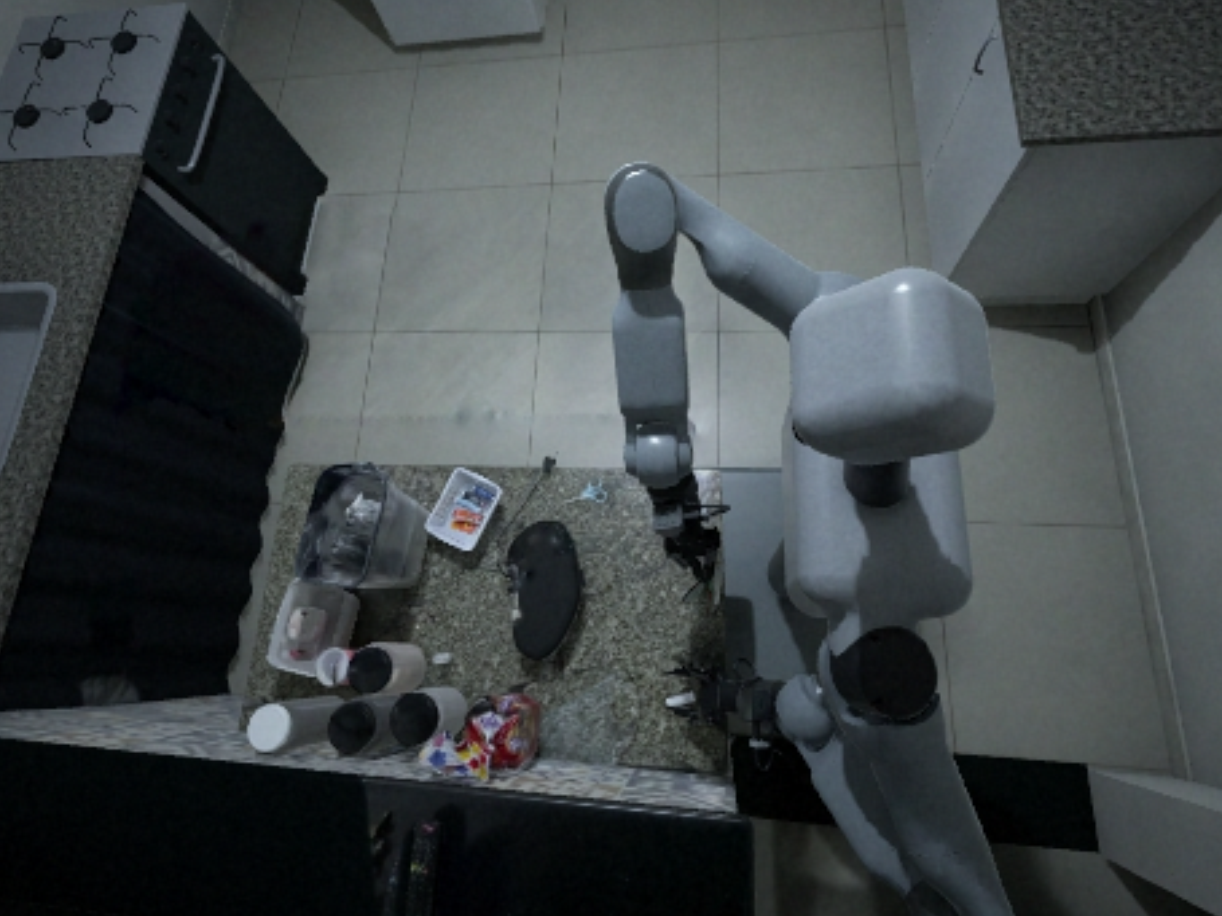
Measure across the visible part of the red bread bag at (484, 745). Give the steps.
Physical size ≈ 21.1 cm
Opposite edges: (448, 775), (537, 703)
Size in the image = √((537 − 448)² + (775 − 703)²) = 114 px
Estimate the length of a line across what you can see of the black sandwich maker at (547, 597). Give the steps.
Physical size ≈ 25.2 cm
Opposite edges: (540, 521), (553, 652)
Size in the image = √((553 − 540)² + (652 − 521)²) = 132 px
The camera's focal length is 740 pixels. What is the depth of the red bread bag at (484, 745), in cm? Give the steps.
Depth = focal length × physical size ÷ size in the image = 740 × 21.1 ÷ 114 = 137.0 cm
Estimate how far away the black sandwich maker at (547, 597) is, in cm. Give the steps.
Depth = focal length × physical size ÷ size in the image = 740 × 25.2 ÷ 132 = 141.3 cm
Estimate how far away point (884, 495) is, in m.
0.836
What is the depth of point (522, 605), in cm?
145.8
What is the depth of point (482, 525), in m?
1.543
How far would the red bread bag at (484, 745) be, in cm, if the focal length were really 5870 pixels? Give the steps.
Depth = focal length × physical size ÷ size in the image = 5870 × 21.1 ÷ 114 = 1086.5 cm
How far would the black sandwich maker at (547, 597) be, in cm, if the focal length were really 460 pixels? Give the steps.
Depth = focal length × physical size ÷ size in the image = 460 × 25.2 ÷ 132 = 87.8 cm
